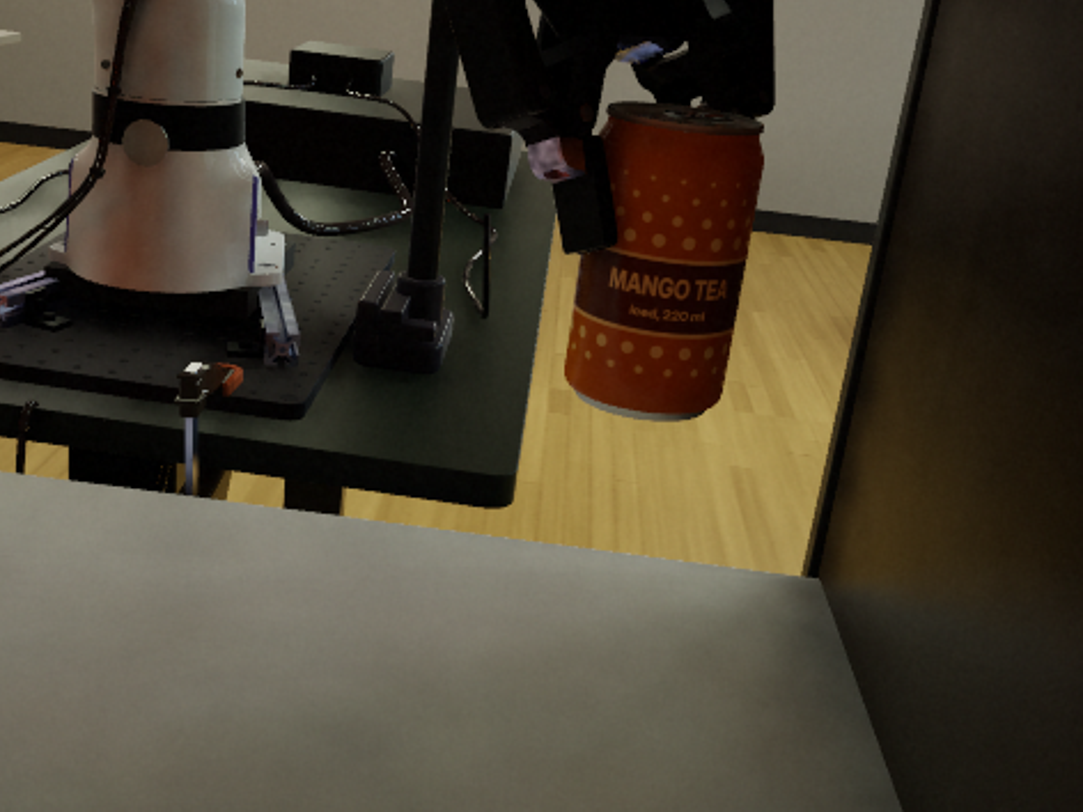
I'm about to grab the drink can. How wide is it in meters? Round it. 0.05 m or so.
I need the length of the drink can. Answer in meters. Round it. Estimated 0.11 m.
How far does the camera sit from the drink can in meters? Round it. Close to 0.46 m.
